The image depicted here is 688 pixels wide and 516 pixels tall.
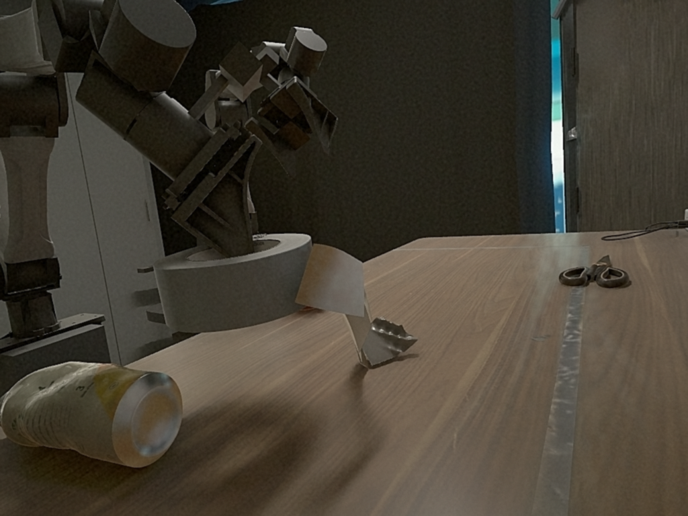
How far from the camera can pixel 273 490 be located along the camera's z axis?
0.981 feet

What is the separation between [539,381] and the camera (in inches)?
16.13

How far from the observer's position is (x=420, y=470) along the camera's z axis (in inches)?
11.96

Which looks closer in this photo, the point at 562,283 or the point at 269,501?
the point at 269,501

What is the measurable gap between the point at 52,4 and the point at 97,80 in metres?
0.084

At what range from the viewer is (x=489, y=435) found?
1.103ft

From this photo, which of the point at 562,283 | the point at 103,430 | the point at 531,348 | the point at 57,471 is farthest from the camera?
the point at 562,283

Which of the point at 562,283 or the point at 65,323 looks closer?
the point at 562,283

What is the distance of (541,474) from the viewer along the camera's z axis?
0.945 ft

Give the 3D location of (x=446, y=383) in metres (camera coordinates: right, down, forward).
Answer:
(0.093, 0.114, 0.426)

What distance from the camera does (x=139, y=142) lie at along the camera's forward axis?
39.8 centimetres

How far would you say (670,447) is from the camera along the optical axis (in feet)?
0.988

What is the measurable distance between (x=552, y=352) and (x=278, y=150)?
53.6 centimetres

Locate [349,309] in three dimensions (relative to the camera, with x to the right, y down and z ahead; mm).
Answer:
(4, 40, 362)

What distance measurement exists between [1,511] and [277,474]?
18.2 cm

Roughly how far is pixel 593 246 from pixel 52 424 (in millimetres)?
1010

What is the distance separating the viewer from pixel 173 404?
360 mm

